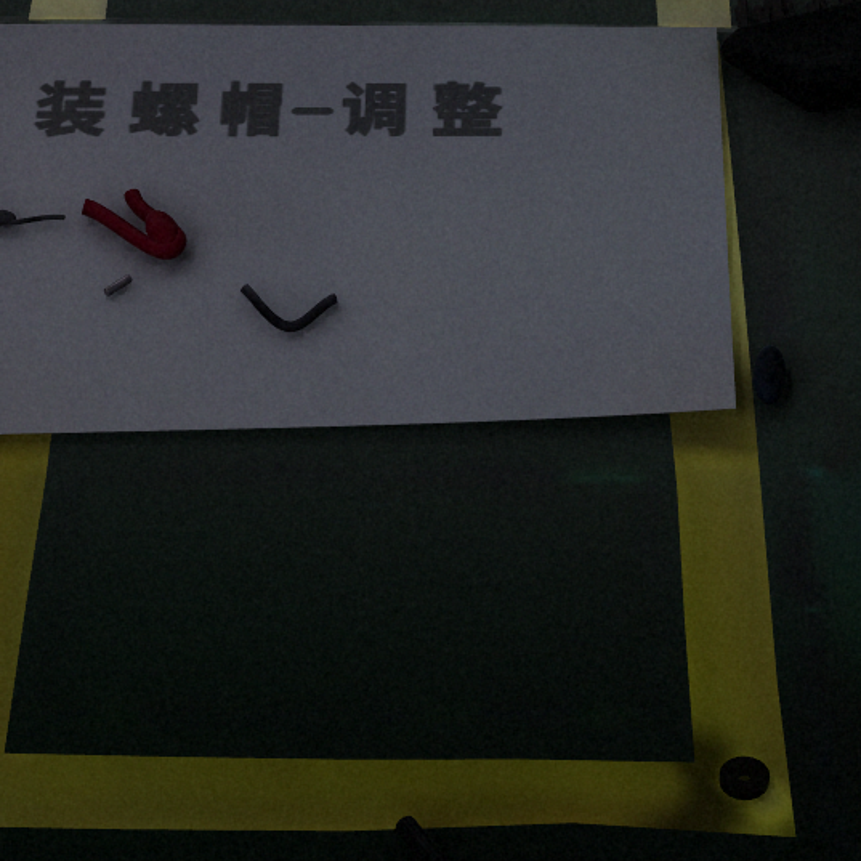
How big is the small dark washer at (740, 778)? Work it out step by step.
Physical size ≈ 1.1 cm
Endpoints: (718, 778), (769, 778)
Apparent size = 769 - 718 = 51 px
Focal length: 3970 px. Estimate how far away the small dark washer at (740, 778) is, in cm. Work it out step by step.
Distance = focal length * physical size / apparent size = 3970 * 1.1 / 51 = 85.6 cm
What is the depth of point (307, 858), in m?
0.836
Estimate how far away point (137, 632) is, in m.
0.885
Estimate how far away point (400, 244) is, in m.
0.977
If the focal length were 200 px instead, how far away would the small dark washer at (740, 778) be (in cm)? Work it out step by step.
Distance = focal length * physical size / apparent size = 200 * 1.1 / 51 = 4.3 cm
